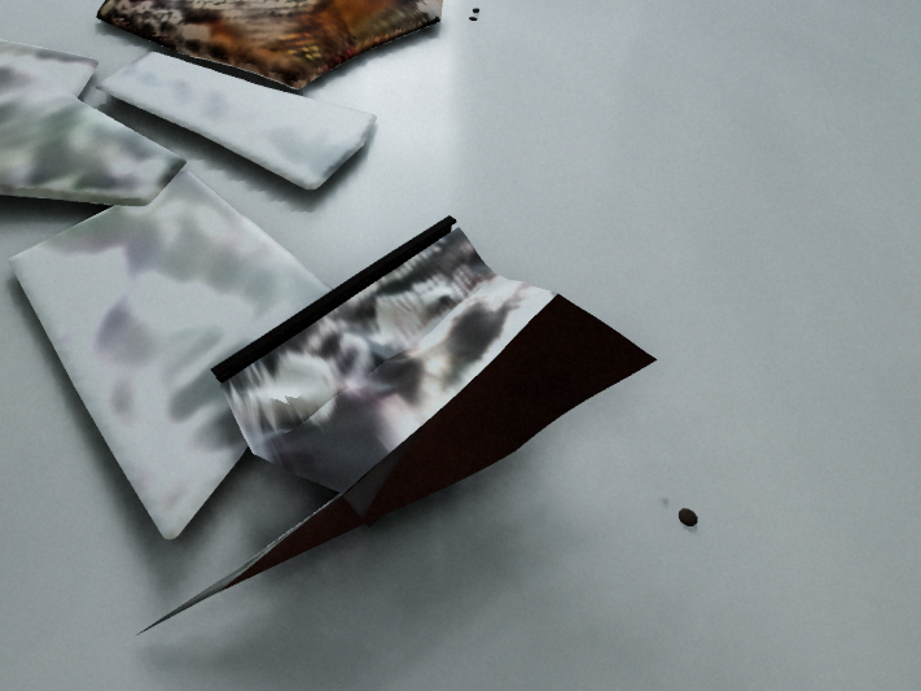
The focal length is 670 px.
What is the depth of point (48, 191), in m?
0.246
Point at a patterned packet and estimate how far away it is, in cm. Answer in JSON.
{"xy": [263, 29], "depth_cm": 34.7}
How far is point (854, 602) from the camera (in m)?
0.170
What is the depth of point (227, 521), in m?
0.169
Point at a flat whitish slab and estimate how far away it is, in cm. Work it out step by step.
Position in the image: (112, 301)
Edge pixels: (83, 403), (312, 272)
Span in pixels = √((312 − 83)² + (403 − 272)²) = 264 px
Real span ≈ 8.1 cm
Depth = focal length × real span ÷ span in pixels = 670 × 8.1 ÷ 264 = 20.6 cm
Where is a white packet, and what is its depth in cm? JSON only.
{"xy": [248, 119], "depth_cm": 29.9}
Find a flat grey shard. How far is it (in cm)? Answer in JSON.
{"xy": [53, 138], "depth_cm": 26.6}
